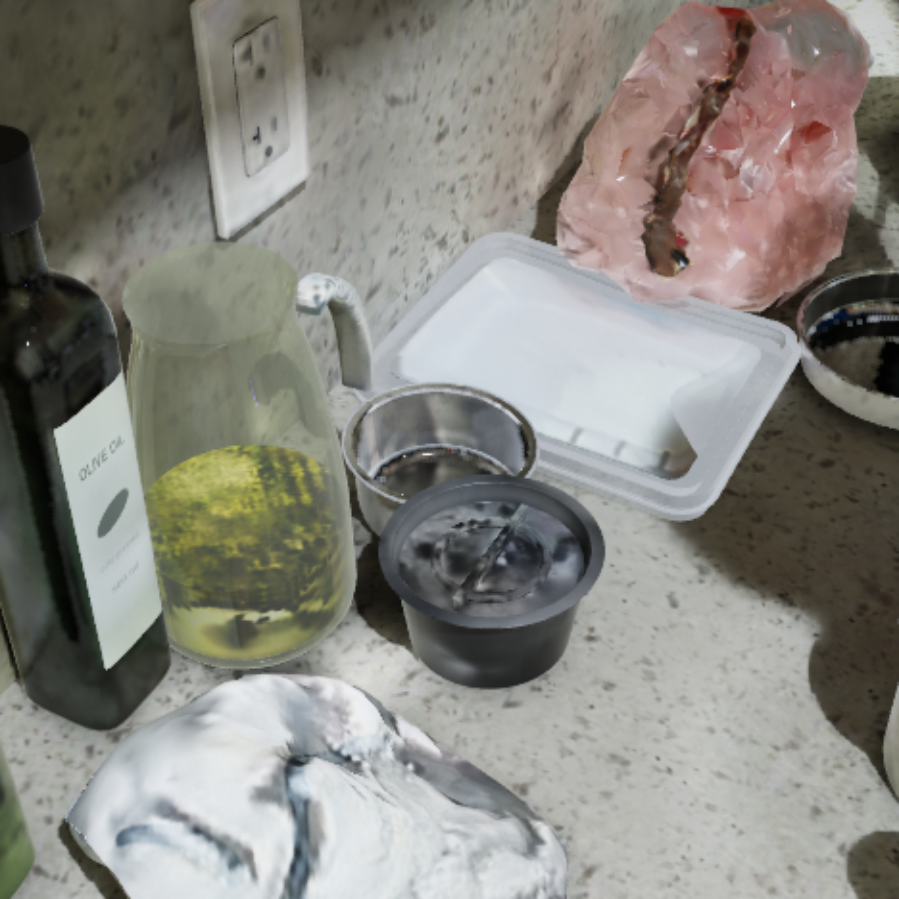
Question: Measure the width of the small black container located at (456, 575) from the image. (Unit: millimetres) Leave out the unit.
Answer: 95

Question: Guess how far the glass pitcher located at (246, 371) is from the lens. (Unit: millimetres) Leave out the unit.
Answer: 592

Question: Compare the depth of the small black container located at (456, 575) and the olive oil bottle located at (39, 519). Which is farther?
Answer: small black container

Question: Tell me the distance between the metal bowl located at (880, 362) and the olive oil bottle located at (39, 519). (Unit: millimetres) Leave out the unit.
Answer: 502

